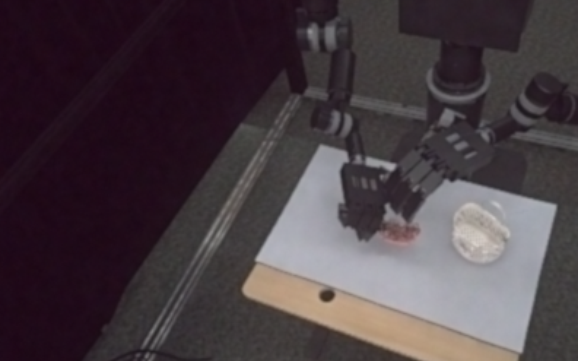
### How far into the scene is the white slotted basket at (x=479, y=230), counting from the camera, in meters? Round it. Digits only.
1.4

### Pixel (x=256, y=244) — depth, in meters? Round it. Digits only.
2.3

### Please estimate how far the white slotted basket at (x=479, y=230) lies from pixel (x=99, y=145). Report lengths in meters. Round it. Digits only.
1.4

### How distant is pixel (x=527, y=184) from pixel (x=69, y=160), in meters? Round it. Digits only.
2.0

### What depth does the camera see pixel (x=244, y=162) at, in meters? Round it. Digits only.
2.7

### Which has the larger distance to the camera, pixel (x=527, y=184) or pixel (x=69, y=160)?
pixel (x=527, y=184)

